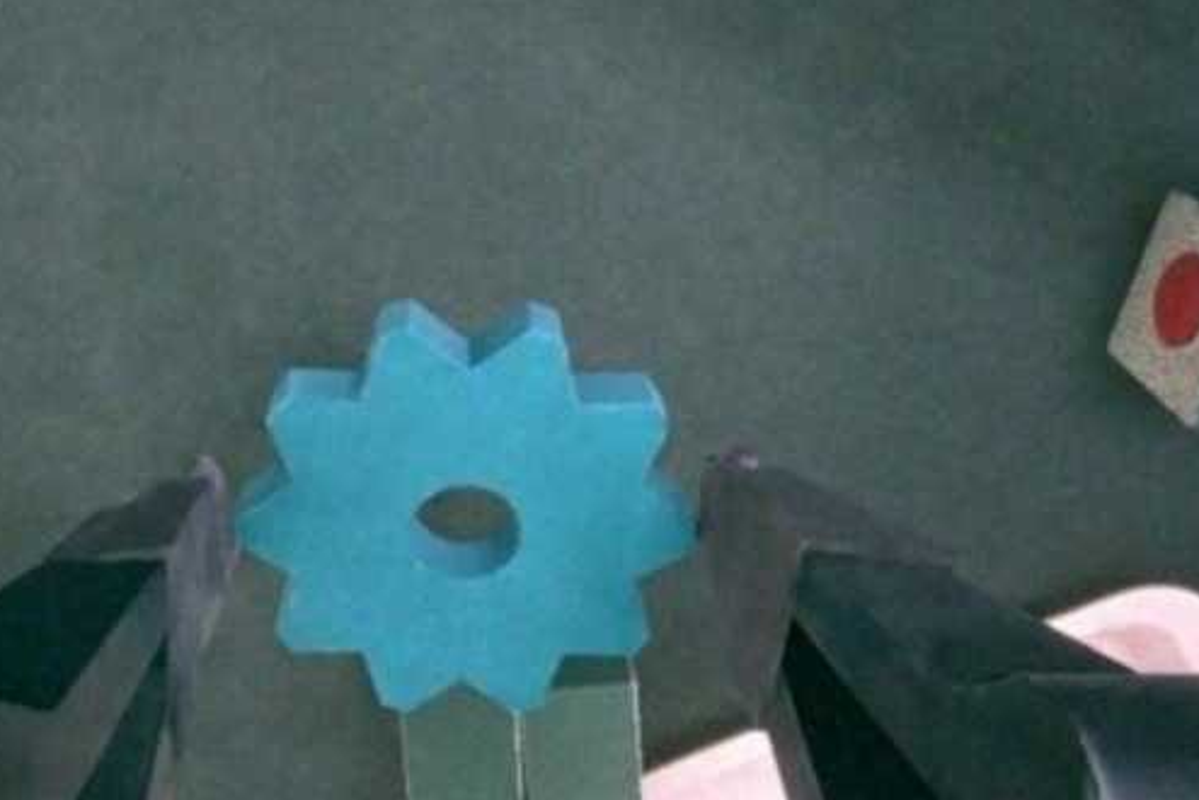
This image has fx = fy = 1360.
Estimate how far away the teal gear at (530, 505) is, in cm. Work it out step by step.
Real size ≈ 5.2 cm
Edges: (237, 505), (689, 505)
Apparent size = 689 − 237 = 452 px
Distance = focal length × real size / apparent size = 1360 × 5.2 / 452 = 15.6 cm
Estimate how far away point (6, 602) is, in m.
0.120
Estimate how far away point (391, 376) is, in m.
0.149
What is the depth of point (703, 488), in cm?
15.5
